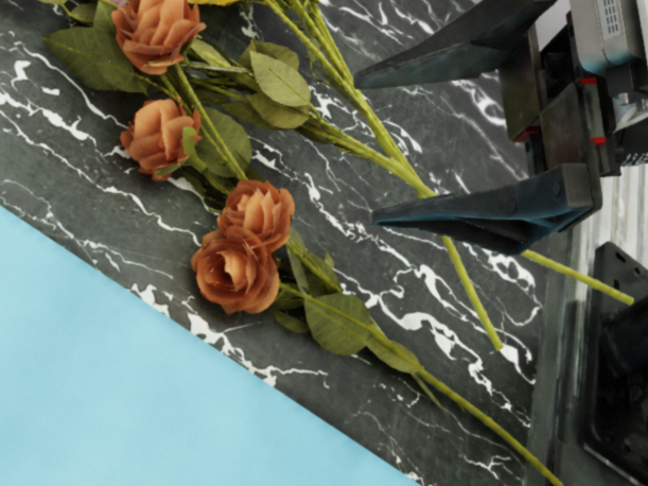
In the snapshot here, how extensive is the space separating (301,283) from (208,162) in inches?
3.55

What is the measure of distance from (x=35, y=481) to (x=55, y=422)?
0.034 metres

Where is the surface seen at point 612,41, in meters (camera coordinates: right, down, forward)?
(0.120, -0.084, 0.568)

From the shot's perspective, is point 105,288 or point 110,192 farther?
point 110,192

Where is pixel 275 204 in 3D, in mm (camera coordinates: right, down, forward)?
(-28, -22, 780)

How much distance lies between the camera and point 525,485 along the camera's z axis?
2.843 feet

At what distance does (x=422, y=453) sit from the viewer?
822mm

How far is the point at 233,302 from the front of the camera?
2.544 feet

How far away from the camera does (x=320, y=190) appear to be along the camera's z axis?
0.892m

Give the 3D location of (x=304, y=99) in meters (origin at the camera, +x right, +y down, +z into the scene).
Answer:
(-0.011, -0.085, 0.809)

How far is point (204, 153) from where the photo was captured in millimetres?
805

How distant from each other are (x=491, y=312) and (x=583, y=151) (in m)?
0.334

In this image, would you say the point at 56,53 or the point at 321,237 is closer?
the point at 56,53

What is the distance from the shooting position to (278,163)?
87.9 cm

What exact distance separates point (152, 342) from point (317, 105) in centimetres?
27.6

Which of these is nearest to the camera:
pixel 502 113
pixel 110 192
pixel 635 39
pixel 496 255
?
pixel 635 39

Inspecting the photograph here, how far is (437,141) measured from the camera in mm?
1009

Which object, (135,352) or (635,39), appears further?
(135,352)

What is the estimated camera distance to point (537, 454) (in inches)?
35.69

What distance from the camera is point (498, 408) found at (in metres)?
0.891

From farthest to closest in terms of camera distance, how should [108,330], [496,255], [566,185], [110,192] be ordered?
[496,255], [110,192], [108,330], [566,185]

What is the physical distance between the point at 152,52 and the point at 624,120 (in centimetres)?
28.4

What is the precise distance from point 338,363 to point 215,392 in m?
0.108
